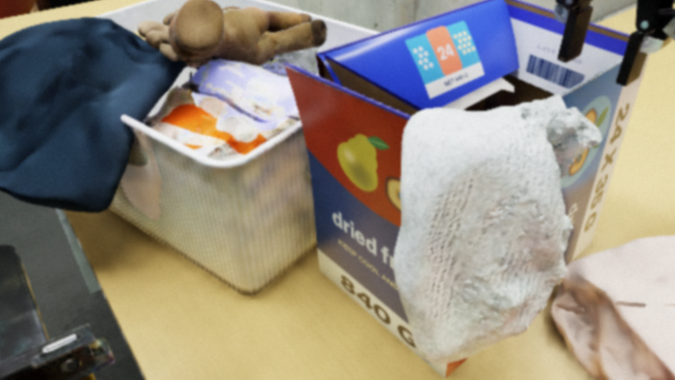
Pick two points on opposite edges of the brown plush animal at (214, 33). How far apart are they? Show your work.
True size ≈ 19.1 cm
Edge pixels: (138, 33), (327, 33)
Size in the image = 327 - 138 = 189 px
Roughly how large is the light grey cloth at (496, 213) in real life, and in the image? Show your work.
True size ≈ 15.7 cm
Edge pixels: (487, 347), (504, 106)
Size in the image = √((504 - 487)² + (347 - 106)²) = 242 px
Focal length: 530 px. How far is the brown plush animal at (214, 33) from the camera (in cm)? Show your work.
Distance from the camera = focal length · true size / size in the image = 530 · 19.1 / 189 = 53.6 cm
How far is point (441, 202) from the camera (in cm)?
30.3
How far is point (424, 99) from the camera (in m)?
0.444
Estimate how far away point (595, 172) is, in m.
0.481
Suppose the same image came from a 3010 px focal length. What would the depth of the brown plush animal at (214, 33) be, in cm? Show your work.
Distance from the camera = focal length · true size / size in the image = 3010 · 19.1 / 189 = 304.2 cm
